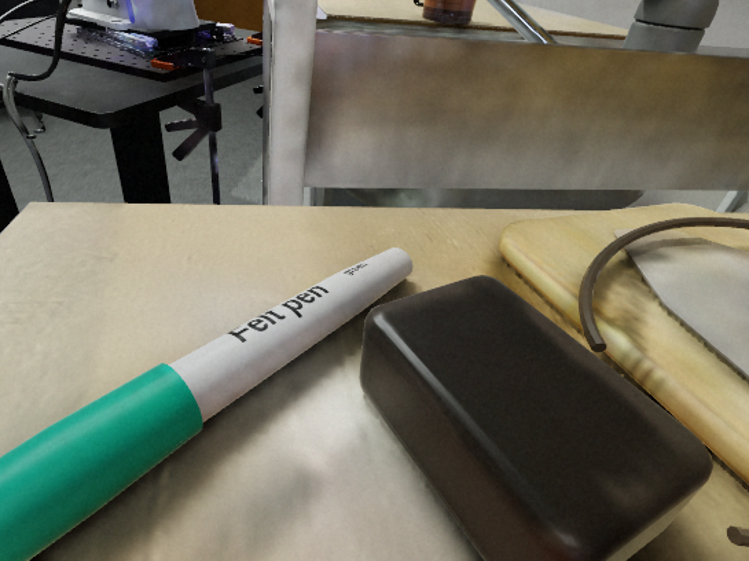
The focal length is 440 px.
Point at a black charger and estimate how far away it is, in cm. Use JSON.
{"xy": [613, 469], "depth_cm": 7.4}
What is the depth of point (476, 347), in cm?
9.5
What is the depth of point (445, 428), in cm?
8.2
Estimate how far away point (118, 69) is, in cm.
64.1
